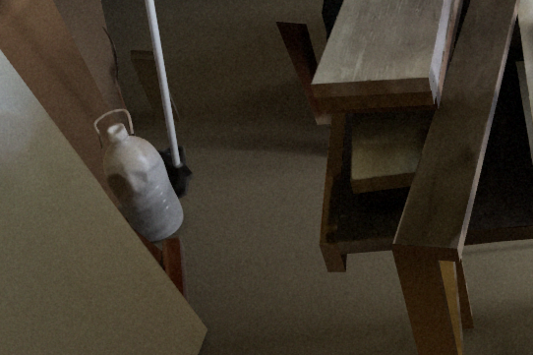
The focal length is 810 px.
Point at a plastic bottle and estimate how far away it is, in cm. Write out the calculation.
Pixel: (133, 187)
Endpoints: (114, 195), (165, 166)
Size in the image = sqrt((165 - 114)^2 + (195 - 166)^2) = 59 px
Actual size: about 15.3 cm
Depth = focal length * actual size / size in the image = 810 * 15.3 / 59 = 210.1 cm
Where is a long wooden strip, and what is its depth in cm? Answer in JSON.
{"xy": [495, 19], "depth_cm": 98.2}
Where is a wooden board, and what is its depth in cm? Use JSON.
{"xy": [364, 55], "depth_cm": 87.7}
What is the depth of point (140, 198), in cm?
213.3
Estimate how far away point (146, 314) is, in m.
1.74
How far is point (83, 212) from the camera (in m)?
1.62
